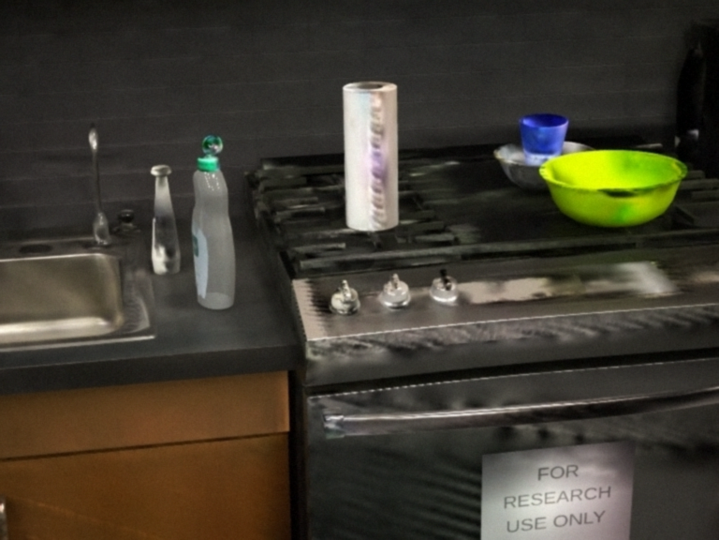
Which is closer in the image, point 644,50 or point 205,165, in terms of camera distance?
point 205,165

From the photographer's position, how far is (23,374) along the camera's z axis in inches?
73.05

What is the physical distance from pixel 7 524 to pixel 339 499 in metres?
0.46

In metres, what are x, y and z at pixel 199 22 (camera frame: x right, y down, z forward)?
(-0.270, -0.417, 2.362)

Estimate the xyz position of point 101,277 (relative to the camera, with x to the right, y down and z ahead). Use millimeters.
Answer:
(-425, 12, 2302)

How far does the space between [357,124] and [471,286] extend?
0.29m

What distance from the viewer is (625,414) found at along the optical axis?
1.92m

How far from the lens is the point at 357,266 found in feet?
6.66

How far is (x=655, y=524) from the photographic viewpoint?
2.07m

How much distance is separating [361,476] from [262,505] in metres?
0.17

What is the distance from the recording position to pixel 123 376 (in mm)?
1883

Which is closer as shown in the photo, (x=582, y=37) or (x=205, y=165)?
(x=205, y=165)

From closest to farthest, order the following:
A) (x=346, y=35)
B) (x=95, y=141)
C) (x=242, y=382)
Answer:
(x=242, y=382)
(x=95, y=141)
(x=346, y=35)

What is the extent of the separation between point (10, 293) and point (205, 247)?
454mm

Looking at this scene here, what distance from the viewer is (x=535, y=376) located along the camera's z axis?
6.393ft

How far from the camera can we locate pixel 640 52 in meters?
2.53

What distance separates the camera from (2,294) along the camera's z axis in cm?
228.5
